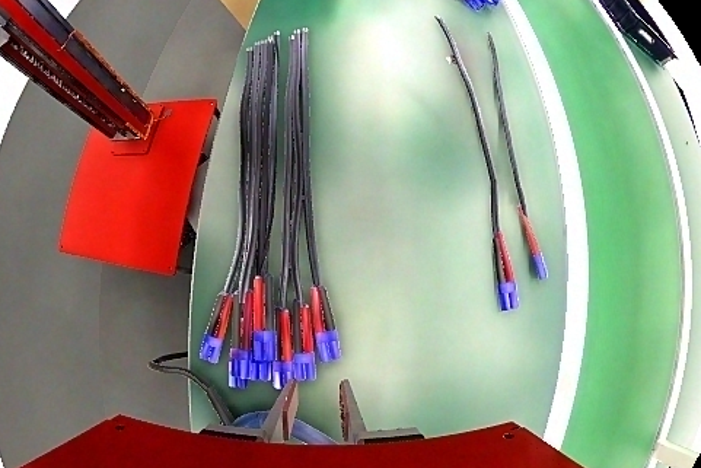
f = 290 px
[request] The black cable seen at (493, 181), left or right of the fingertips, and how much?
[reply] Should be 16.8 cm right.
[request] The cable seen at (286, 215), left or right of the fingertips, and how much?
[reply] Should be 2.8 cm left.
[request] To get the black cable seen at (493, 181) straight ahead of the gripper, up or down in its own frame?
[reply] The gripper should go up.
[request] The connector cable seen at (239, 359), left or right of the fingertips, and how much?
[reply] Should be 6.3 cm left.
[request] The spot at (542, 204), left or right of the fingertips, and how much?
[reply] Should be 23.6 cm right.
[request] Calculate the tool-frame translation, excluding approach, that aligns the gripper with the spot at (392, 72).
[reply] Move 7.6 cm right and 29.9 cm up.
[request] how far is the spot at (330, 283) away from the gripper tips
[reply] About 8.9 cm.
